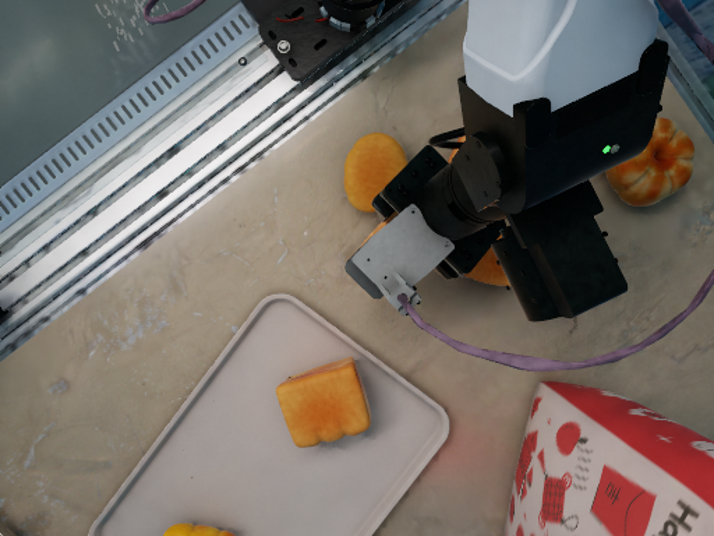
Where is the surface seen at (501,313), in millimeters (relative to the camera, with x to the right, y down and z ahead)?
(168, 53, 501)

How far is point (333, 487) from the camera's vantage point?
50.3 cm

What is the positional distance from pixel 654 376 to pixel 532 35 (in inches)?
19.85

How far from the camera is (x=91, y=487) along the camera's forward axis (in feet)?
1.641

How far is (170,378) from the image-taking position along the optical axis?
496 mm

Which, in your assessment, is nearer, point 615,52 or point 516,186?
point 615,52

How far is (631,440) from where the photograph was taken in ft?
1.139

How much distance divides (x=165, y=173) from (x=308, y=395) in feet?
0.961

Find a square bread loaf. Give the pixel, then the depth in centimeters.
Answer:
(320, 397), 44.3 centimeters

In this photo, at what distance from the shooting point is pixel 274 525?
504mm

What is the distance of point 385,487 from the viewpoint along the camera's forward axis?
1.656ft

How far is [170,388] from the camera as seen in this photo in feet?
1.629

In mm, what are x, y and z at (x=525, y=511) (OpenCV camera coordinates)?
(173, 251, 443)

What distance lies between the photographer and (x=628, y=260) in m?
0.501

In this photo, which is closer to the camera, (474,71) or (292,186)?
(474,71)

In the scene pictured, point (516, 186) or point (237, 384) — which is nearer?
point (516, 186)

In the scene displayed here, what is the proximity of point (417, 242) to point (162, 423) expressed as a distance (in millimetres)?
372

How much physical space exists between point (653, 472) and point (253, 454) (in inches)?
15.37
